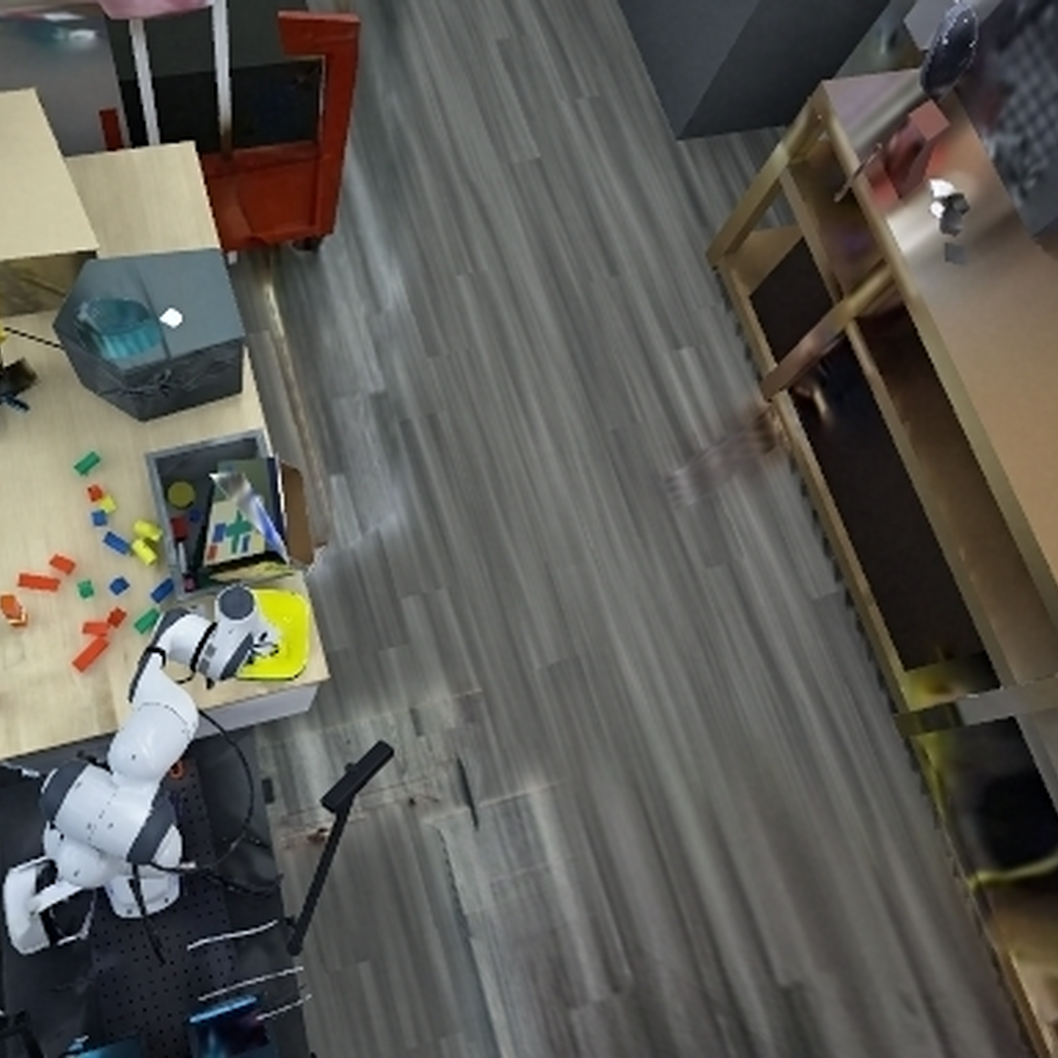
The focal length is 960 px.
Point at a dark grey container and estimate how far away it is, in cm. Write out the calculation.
Position in the image: (180, 301)
Edge pixels: (66, 355), (236, 307)
Apparent span = sqrt((236 - 66)**2 + (355 - 307)**2) = 177 px
Actual span ~ 41.3 cm
Distance from the camera = focal length * actual span / apparent span = 960 * 41.3 / 177 = 224.0 cm
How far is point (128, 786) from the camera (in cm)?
151.6
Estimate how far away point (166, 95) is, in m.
2.737
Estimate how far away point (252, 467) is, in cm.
212.3
